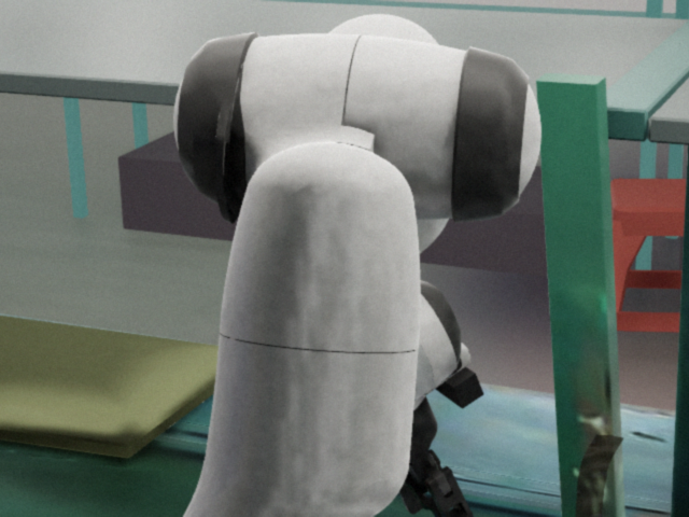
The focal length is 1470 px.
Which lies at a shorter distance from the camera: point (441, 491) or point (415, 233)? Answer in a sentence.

For point (441, 491) versus point (415, 233), closer to the camera is point (415, 233).

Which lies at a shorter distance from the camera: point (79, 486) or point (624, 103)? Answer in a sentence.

For point (79, 486) versus point (624, 103), closer to the camera is point (624, 103).

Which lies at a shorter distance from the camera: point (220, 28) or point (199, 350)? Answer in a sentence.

For point (220, 28) versus point (199, 350), closer to the camera is point (220, 28).

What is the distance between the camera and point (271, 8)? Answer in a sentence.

Point (271, 8) appears at a camera distance of 1.65 m.

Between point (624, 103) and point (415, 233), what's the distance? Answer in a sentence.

Point (624, 103) and point (415, 233) are 0.40 m apart.

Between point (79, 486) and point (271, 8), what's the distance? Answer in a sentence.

Point (79, 486) and point (271, 8) sit about 0.63 m from each other.

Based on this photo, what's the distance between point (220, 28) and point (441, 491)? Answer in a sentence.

The actual distance between point (220, 28) and point (441, 491) is close to 0.54 m.

